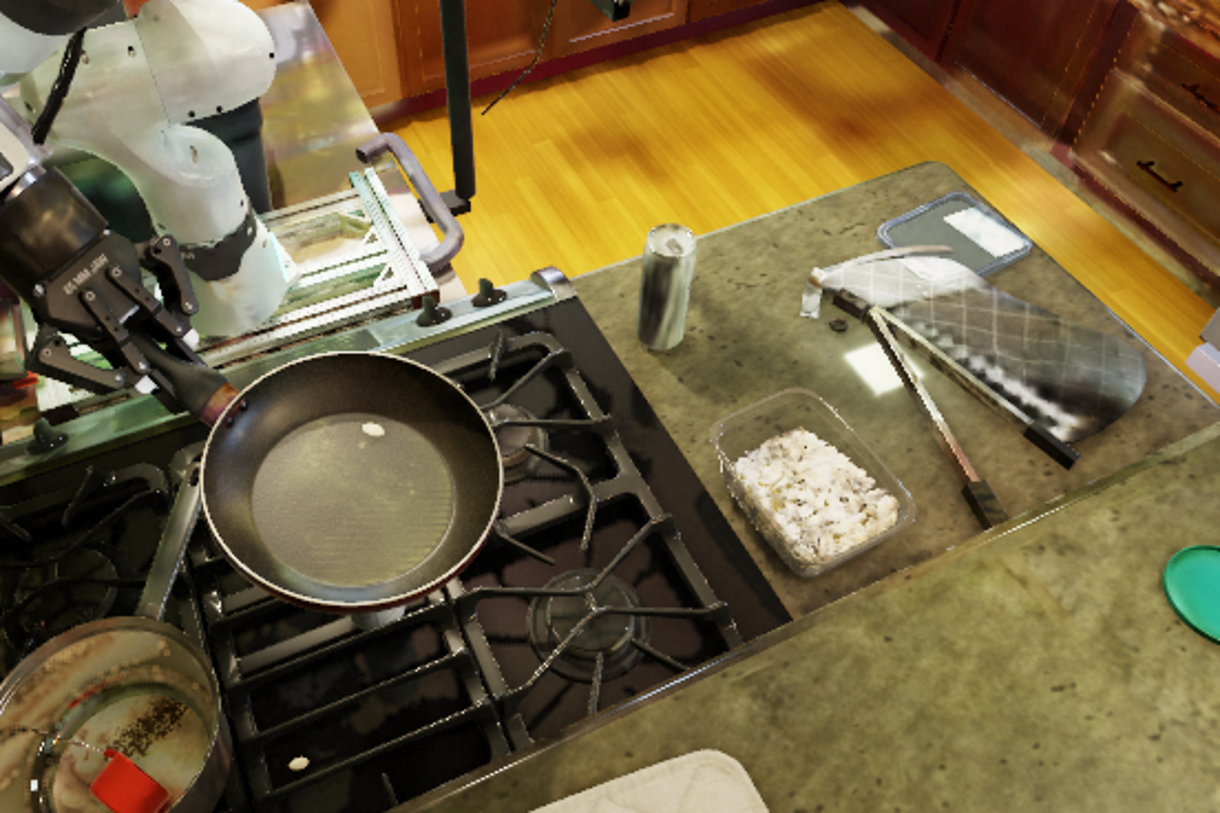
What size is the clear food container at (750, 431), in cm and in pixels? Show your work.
True size ≈ 18.7 cm
Edges: (753, 404), (864, 551)
Apparent size = √((864 - 753)² + (551 - 404)²) = 184 px
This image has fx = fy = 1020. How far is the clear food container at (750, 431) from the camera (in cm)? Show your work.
Depth = focal length × true size / apparent size = 1020 × 18.7 / 184 = 103.7 cm
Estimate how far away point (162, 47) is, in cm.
100.4
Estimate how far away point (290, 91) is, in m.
1.686
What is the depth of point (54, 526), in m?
1.039
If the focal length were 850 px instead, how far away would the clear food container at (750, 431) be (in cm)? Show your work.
Depth = focal length × true size / apparent size = 850 × 18.7 / 184 = 86.4 cm
